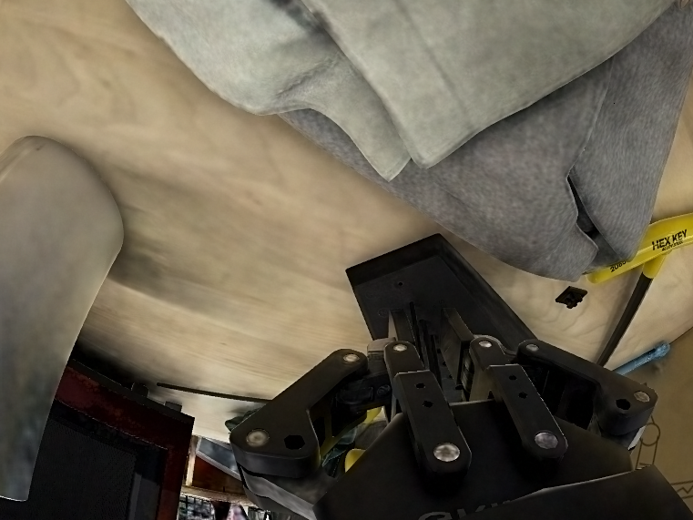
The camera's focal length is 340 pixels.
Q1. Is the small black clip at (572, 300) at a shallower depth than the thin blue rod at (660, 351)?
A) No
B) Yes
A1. B

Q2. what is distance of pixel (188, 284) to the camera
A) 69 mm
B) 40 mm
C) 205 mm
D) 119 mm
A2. C

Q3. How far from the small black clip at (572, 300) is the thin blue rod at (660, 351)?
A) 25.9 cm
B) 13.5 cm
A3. A

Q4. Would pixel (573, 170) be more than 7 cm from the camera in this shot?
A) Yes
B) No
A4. A

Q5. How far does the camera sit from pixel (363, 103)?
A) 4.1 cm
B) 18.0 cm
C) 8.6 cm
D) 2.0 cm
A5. C

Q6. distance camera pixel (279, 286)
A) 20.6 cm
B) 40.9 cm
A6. A

